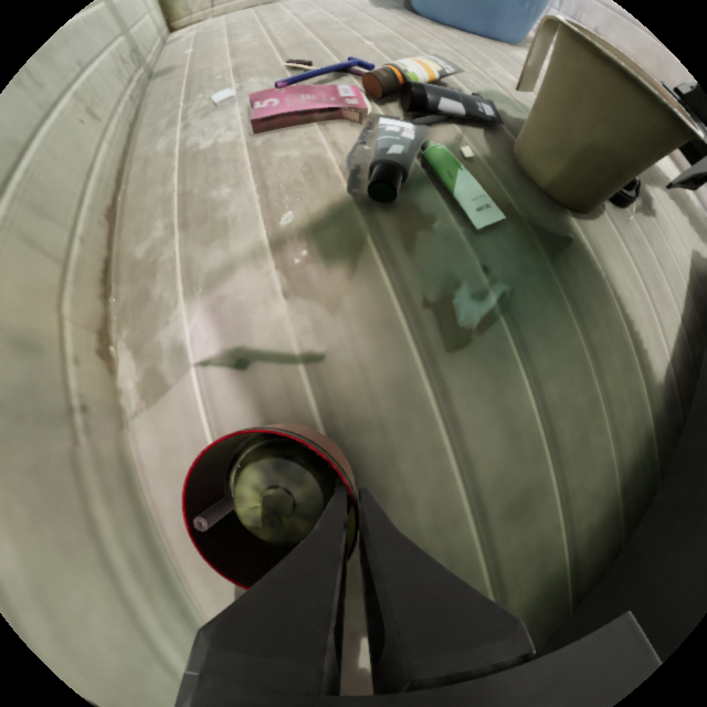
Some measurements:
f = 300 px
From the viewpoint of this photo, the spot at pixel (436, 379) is 16.8 centimeters away.
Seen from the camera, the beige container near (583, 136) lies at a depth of 13.1 centimeters.
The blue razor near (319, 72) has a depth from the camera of 21.1 centimeters.
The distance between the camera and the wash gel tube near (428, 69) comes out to 19.7 centimeters.
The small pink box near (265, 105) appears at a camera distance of 19.5 centimeters.
